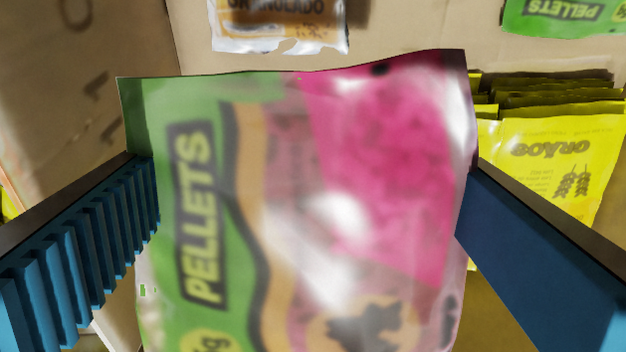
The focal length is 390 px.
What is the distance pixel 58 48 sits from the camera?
147 mm

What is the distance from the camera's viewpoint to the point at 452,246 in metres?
0.087

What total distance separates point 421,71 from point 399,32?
197 mm

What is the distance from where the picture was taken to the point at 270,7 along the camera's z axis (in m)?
0.237

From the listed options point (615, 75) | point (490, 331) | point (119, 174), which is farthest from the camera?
point (615, 75)

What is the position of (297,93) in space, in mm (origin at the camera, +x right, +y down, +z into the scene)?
(-3, -16, 74)

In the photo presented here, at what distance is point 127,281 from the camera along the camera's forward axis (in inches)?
8.04

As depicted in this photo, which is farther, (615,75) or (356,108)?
(615,75)

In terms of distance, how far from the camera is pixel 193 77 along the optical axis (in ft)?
0.243

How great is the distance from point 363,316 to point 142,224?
0.171 ft

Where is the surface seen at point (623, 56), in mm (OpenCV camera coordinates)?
(206, -79, 257)

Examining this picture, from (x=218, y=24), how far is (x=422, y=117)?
0.209 meters

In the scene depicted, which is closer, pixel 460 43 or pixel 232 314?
pixel 232 314

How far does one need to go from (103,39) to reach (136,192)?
134 millimetres

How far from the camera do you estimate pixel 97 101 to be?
0.171 metres

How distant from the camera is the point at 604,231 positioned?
280 millimetres

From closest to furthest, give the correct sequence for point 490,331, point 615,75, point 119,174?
1. point 119,174
2. point 490,331
3. point 615,75

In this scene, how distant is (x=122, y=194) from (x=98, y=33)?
0.452 ft

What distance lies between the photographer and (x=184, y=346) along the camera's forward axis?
9.9cm

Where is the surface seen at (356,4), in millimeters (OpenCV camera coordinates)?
(27, -107, 241)

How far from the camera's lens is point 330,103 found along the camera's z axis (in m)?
0.074

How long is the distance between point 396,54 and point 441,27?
32mm

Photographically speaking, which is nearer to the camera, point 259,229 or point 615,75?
point 259,229
